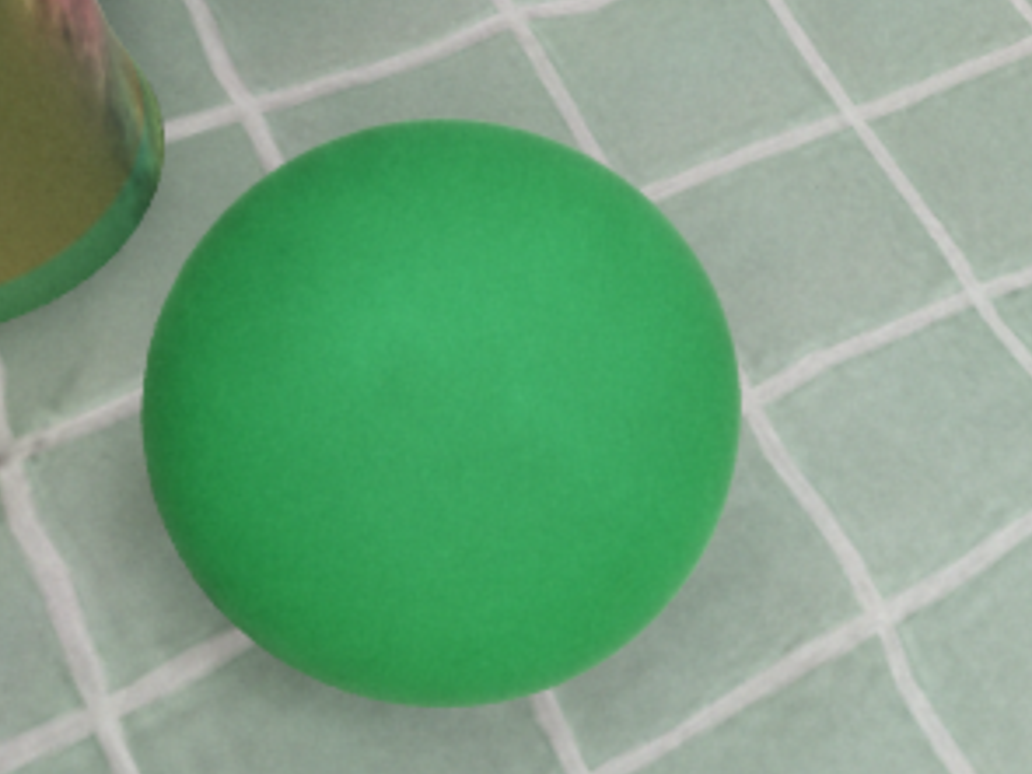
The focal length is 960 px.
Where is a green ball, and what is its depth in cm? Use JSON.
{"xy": [491, 418], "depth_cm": 7.9}
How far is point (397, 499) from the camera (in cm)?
7.9
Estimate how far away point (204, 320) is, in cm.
8.3
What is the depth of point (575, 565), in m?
0.09
